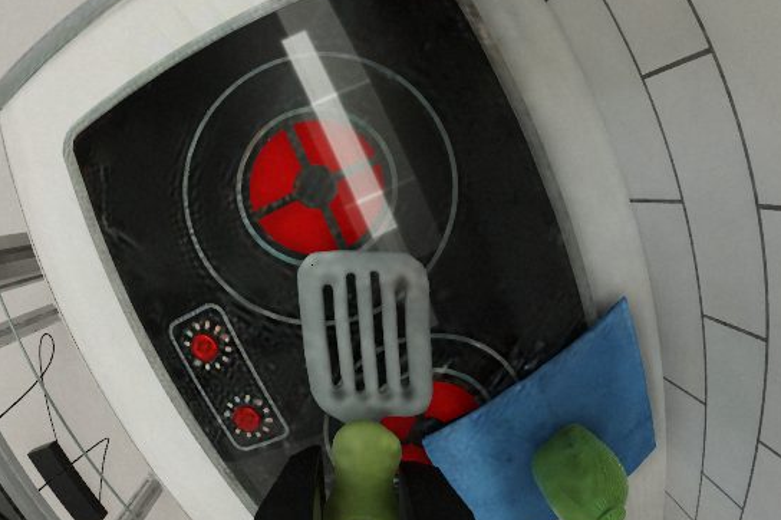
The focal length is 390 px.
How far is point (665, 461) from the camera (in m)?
0.175
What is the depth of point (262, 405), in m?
0.159
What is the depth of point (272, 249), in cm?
14.7
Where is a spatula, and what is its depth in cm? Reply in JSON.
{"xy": [355, 502], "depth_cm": 9.6}
